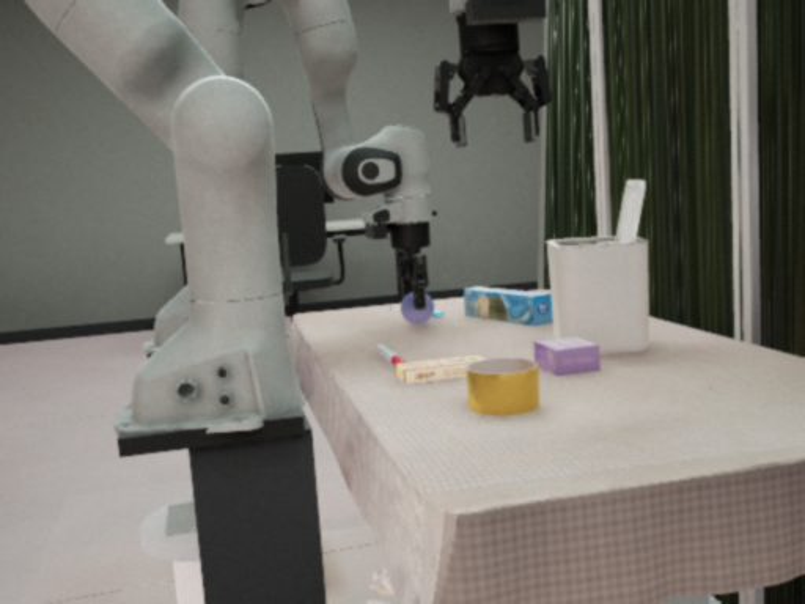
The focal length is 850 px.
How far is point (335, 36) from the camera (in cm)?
146.4
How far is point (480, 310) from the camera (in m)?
1.647
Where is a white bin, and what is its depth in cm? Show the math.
Pixel: (618, 274)
Endpoints: (548, 272), (647, 264)
Size in pixels = √((647 − 548)² + (272 − 264)²) = 99 px
Actual size ≈ 14.8 cm
Depth = focal length × actual size / size in pixels = 850 × 14.8 / 99 = 127.1 cm
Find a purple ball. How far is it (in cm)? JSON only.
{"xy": [422, 315], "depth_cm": 160.0}
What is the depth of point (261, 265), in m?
0.972
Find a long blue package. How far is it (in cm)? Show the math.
Pixel: (477, 298)
Endpoints: (507, 322), (510, 289)
Size in pixels = √((510 − 507)² + (322 − 289)²) = 33 px
Actual size ≈ 6.1 cm
Depth = focal length × actual size / size in pixels = 850 × 6.1 / 33 = 157.1 cm
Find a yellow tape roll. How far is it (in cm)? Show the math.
Pixel: (507, 379)
Endpoints: (467, 386), (539, 386)
Size in pixels = 539 − 467 = 72 px
Actual size ≈ 8.4 cm
Depth = focal length × actual size / size in pixels = 850 × 8.4 / 72 = 99.2 cm
